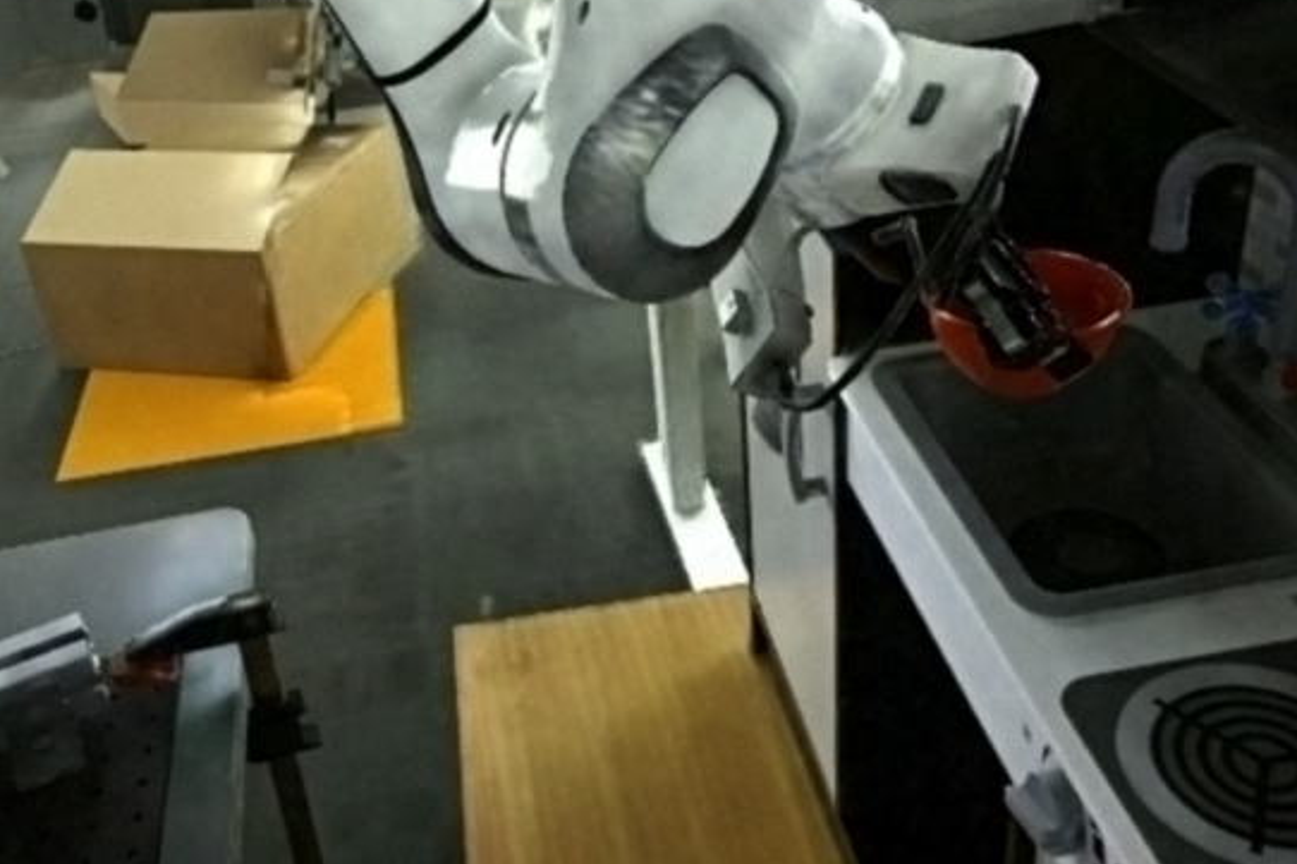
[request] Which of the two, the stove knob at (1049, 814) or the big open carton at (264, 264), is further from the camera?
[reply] The big open carton sits farther back.
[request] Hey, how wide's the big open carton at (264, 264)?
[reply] About 77 centimeters across.
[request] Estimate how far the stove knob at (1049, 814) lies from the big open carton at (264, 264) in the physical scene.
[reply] I get 209 centimeters.
